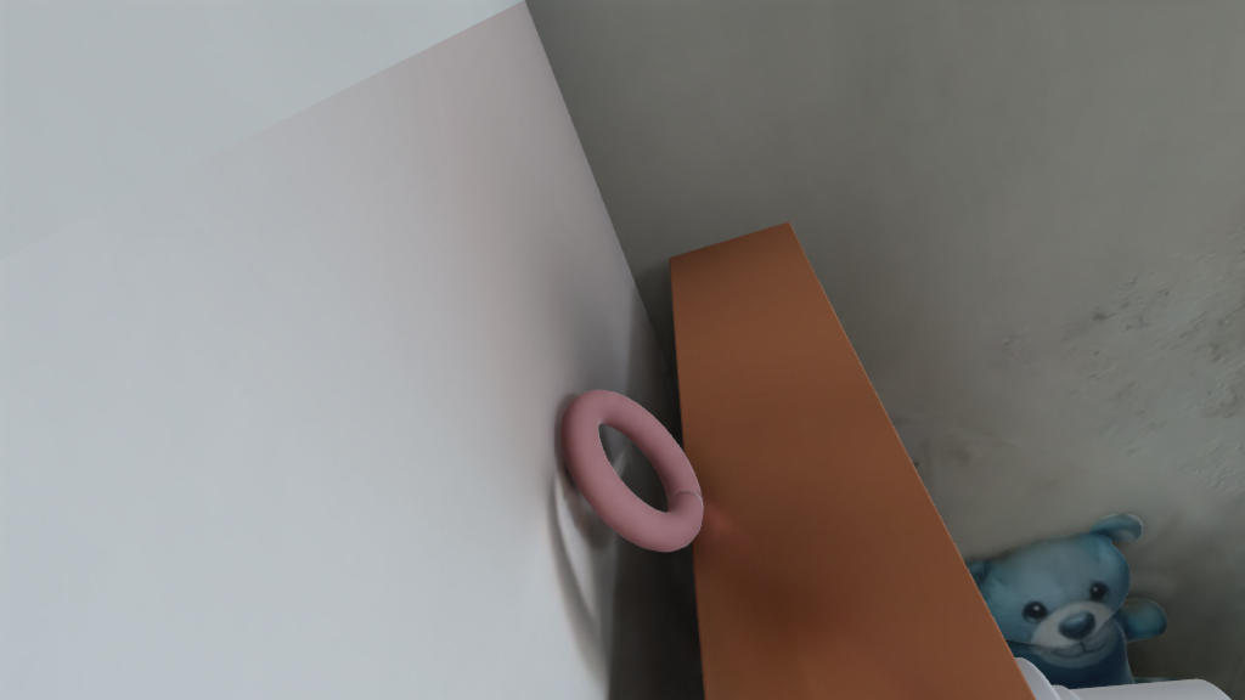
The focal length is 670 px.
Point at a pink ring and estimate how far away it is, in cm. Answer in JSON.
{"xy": [597, 478], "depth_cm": 19.4}
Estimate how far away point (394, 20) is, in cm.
17.5
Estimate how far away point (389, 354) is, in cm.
13.0
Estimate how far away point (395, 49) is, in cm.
17.1
